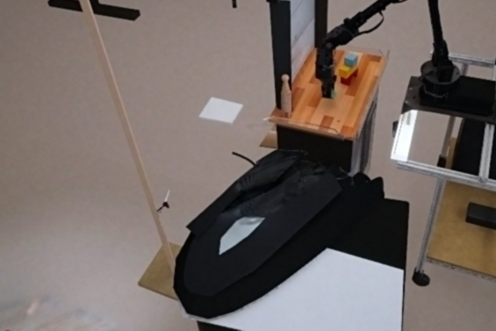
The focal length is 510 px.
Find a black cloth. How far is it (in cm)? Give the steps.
Location: (276, 209)
Edges: (180, 302), (337, 165)
Apparent size = sqrt((337 - 180)^2 + (302 - 165)^2) = 208 px
Real size ≈ 50.8 cm
Distance = focal length * real size / apparent size = 510 * 50.8 / 208 = 124.6 cm
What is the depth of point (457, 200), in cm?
165.2
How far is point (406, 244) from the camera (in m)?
1.18
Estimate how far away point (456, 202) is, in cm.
164.7
